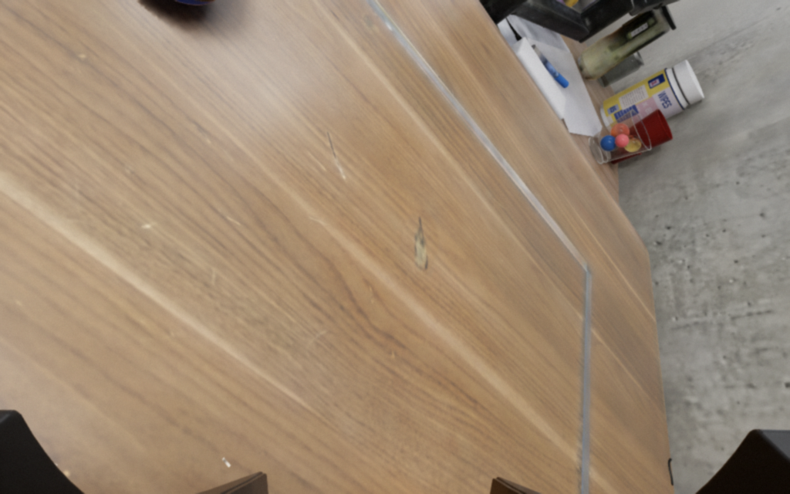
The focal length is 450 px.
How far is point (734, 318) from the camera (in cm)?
67.5
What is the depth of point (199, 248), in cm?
23.8
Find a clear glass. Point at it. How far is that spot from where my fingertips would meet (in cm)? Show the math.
Where the fingertips would meet: at (380, 486), depth ≈ 14.9 cm
Clear glass: at (619, 146), depth ≈ 95.0 cm
Ahead = object depth - fingertip depth = 95.0 - 14.9 = 80.1 cm
Right of the fingertips ≈ 48.1 cm
Down from the fingertips ≈ -29.3 cm
Distance = √(ahead² + right² + down²) = √(80.1² + 48.1² + (-29.3)²) = 97.9 cm
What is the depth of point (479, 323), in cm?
39.4
